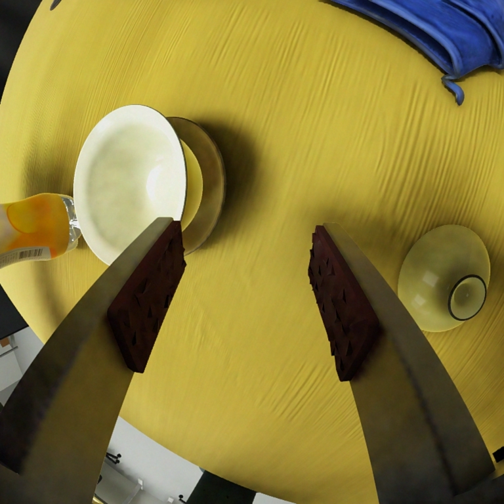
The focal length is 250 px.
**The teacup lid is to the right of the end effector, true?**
yes

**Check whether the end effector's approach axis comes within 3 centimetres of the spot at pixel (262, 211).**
yes

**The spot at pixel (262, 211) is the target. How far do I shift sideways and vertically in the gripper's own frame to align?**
Move 0.7 centimetres right and 1.8 centimetres down.

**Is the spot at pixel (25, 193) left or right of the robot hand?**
My answer: left.

